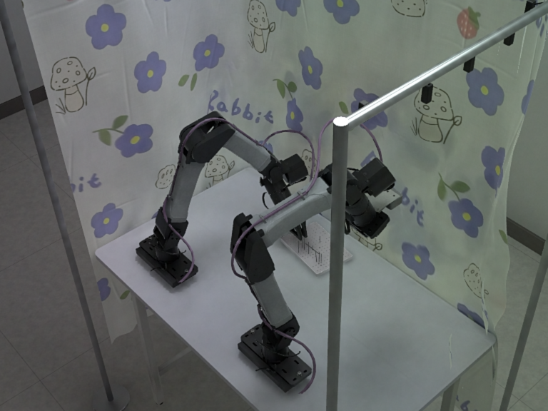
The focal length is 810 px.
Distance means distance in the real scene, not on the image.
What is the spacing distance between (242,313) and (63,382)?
1.064 meters

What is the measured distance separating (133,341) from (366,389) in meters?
1.311

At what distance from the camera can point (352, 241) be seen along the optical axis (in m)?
2.341

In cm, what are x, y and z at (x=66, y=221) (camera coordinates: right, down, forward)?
(-91.3, 7.0, 353.8)

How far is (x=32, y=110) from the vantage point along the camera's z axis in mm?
2000

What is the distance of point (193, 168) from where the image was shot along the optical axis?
207.6cm

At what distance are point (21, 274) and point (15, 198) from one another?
49.3cm

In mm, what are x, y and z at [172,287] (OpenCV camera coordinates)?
(-281, 227, 2225)

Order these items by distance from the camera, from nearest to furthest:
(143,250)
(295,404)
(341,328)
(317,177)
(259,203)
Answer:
(317,177) < (295,404) < (341,328) < (143,250) < (259,203)

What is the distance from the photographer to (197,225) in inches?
94.85

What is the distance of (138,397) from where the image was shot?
2843 mm

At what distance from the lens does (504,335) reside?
3002 mm

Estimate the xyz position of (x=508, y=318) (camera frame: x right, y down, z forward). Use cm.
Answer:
(88.9, 42.9, 305.9)

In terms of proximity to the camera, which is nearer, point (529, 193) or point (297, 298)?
point (297, 298)

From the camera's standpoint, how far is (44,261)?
335.8 centimetres

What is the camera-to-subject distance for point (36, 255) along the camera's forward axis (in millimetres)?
3387

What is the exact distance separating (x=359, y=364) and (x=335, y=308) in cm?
80.1

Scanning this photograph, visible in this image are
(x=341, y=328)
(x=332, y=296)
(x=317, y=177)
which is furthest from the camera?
(x=341, y=328)

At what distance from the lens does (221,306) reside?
2.170 metres

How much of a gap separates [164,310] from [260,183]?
445 mm

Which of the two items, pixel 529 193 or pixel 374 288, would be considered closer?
pixel 374 288

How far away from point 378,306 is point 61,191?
2.011 meters

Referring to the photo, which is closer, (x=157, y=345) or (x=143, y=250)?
(x=143, y=250)
